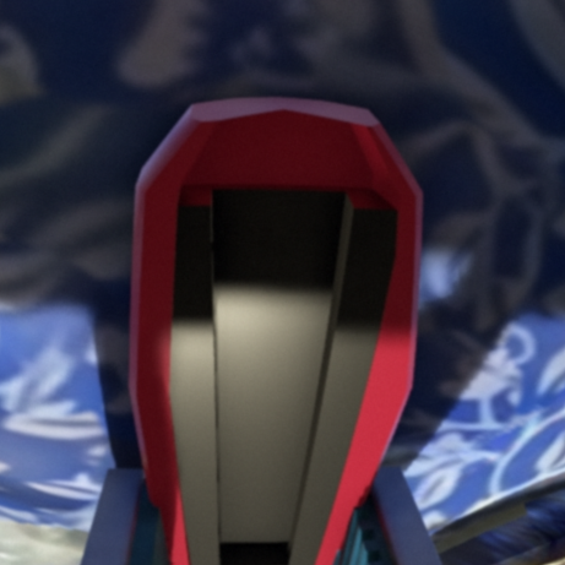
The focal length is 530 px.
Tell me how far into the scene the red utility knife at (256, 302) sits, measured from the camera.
55 mm
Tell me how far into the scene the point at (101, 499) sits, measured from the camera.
68 mm
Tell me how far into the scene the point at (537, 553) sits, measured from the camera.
86 mm
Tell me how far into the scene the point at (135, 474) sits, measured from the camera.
74 mm
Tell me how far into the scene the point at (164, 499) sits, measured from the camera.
68 mm
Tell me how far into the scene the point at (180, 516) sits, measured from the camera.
71 mm
